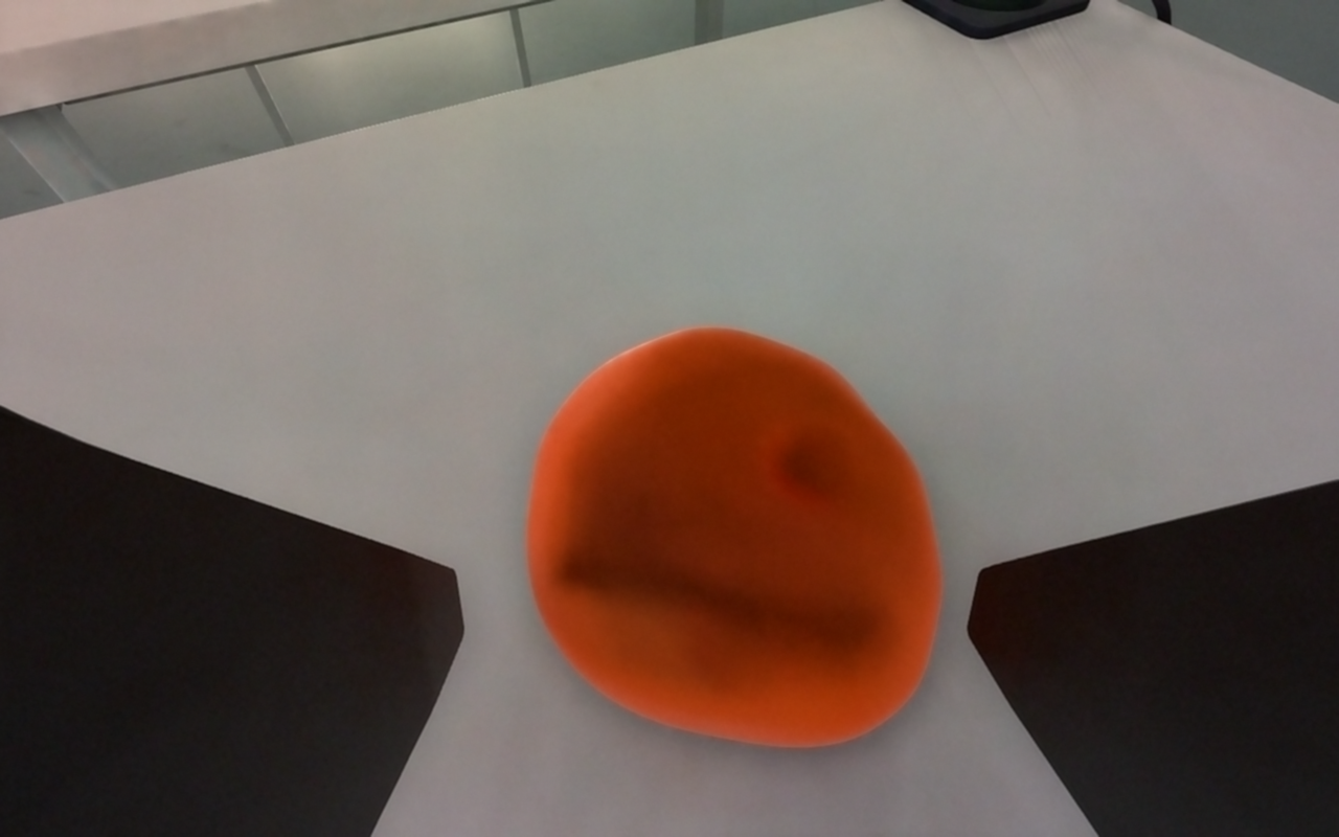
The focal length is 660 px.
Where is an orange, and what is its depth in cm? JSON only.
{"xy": [726, 618], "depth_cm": 8.7}
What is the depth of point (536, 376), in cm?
18.3
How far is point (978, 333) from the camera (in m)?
0.191
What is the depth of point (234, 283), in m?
0.207
